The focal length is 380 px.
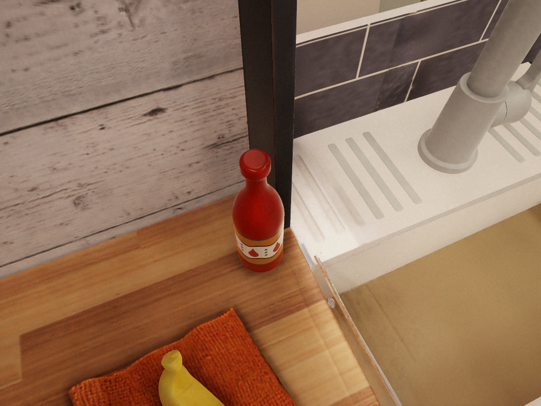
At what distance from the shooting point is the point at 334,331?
254 millimetres

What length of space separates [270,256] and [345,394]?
9.6 cm

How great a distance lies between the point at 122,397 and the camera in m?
0.223

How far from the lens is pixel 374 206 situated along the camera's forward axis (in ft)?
1.004

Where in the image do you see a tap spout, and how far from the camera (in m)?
[496, 75], 0.254 m

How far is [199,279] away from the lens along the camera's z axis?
0.274m

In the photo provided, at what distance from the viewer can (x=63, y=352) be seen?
0.810 ft

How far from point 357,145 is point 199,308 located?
0.195 metres

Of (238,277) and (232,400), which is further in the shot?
(238,277)

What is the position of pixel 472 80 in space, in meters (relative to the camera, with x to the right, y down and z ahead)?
(0.143, -0.087, 0.269)

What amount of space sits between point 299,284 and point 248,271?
0.038 m

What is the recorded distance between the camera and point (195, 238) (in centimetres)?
29.2

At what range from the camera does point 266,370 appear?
0.748 feet

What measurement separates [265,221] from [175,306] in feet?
0.325

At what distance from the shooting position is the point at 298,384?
9.29 inches

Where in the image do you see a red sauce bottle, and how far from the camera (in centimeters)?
(255,219), 21.6 centimeters

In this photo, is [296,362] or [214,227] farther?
[214,227]

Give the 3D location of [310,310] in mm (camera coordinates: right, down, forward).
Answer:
(27, 74, 261)

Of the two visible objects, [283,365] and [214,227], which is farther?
[214,227]
